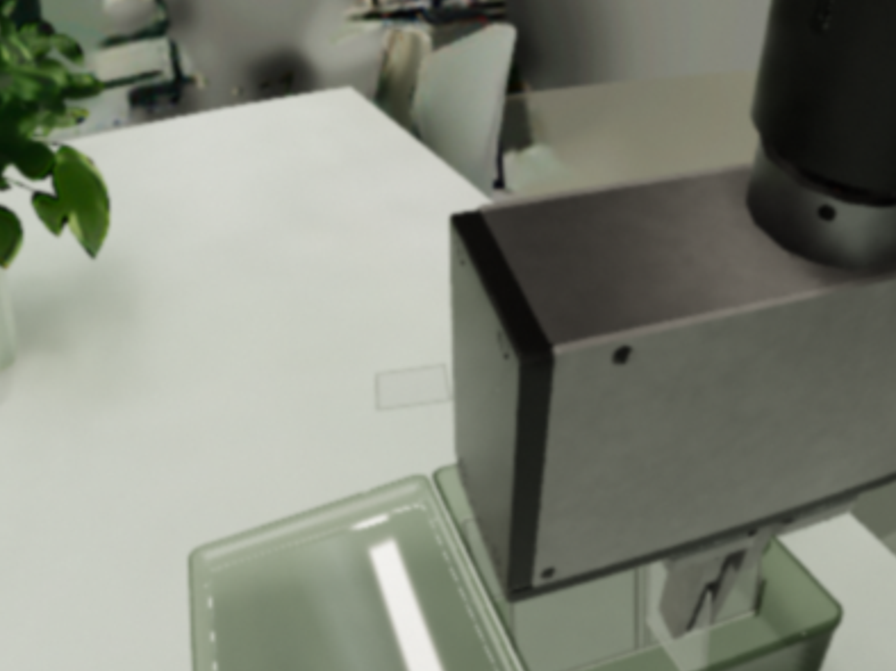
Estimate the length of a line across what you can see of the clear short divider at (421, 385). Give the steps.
True size ≈ 4.7 cm
Endpoints: (375, 392), (447, 382)
Size in the image = sqrt((447 - 375)^2 + (392 - 382)^2) = 73 px
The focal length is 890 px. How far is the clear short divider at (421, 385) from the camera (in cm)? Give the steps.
Distance from the camera = focal length * true size / size in the image = 890 * 4.7 / 73 = 57.3 cm
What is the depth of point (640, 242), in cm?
16.9
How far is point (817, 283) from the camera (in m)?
0.16
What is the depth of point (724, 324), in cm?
15.6
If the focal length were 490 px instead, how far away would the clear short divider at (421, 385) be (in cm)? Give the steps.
Distance from the camera = focal length * true size / size in the image = 490 * 4.7 / 73 = 31.5 cm
